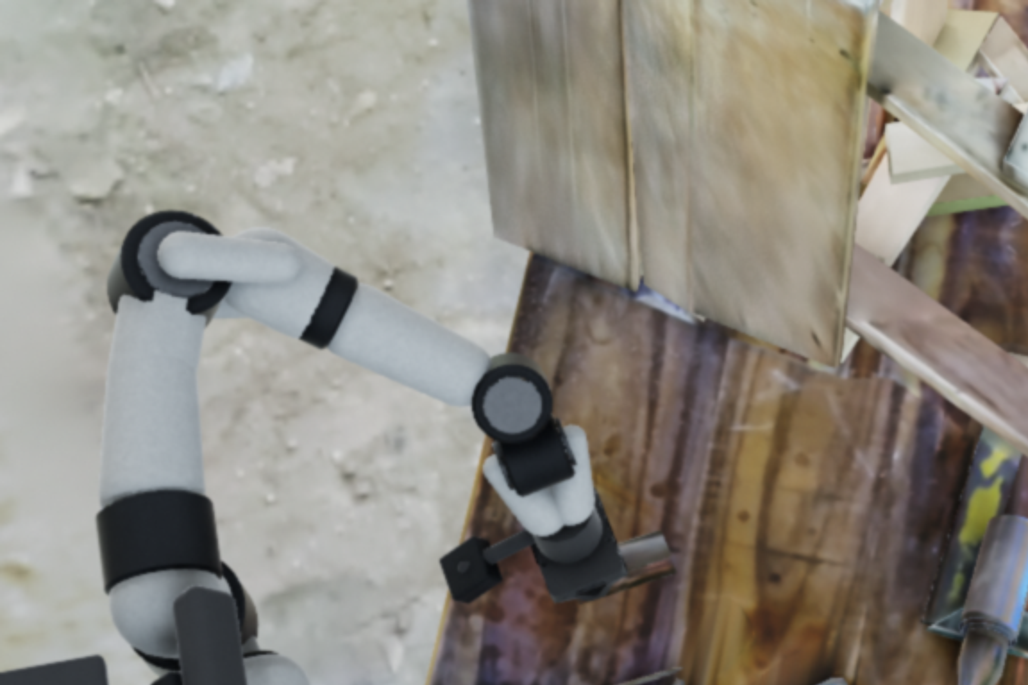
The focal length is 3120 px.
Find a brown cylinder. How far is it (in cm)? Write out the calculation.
Location: (1016, 544)
Opposite edges: (965, 602), (1022, 618)
Apparent span = sqrt((1022 - 965)**2 + (618 - 602)**2) = 59 px
Real span ~ 5.1 cm
Distance from the camera = focal length * real span / apparent span = 3120 * 5.1 / 59 = 269.7 cm
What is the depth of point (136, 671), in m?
3.566
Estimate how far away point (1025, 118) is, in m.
2.390
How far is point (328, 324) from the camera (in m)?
2.429
